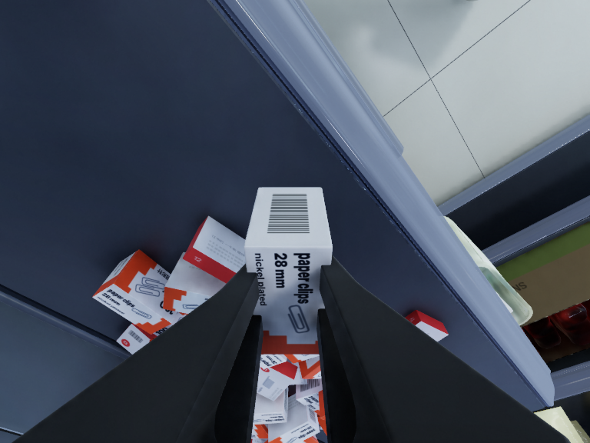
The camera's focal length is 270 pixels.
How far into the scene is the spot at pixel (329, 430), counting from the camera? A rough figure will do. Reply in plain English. Looking through the camera, the spot at pixel (329, 430) is about 7 cm away.
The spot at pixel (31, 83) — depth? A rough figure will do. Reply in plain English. By my estimate, the spot at pixel (31, 83) is 15 cm from the camera.
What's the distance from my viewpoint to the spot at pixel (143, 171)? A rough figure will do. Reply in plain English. By my estimate, the spot at pixel (143, 171) is 18 cm from the camera.
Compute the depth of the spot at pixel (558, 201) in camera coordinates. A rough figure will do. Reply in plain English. The distance from the camera to the spot at pixel (558, 201) is 110 cm.
